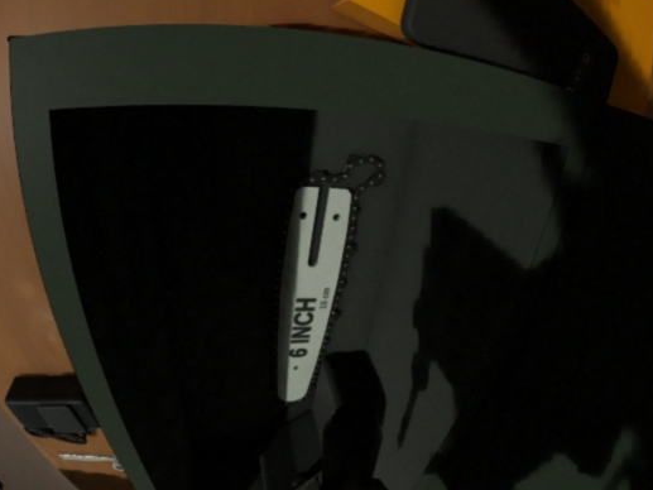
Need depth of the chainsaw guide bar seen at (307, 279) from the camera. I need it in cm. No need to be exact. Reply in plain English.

The chainsaw guide bar seen at (307, 279) appears at a camera distance of 24cm.

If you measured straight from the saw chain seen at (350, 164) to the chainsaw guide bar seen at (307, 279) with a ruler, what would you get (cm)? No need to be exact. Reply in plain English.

A straight line from the saw chain seen at (350, 164) to the chainsaw guide bar seen at (307, 279) would be 8cm long.

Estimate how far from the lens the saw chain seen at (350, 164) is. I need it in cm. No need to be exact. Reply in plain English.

In this image, the depth of the saw chain seen at (350, 164) is roughly 21cm.

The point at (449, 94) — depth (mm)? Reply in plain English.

Measured from the camera, the point at (449, 94) is 87mm away.

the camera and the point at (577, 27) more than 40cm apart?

No

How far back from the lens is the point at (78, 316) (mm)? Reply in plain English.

The camera sees the point at (78, 316) at a depth of 93mm.

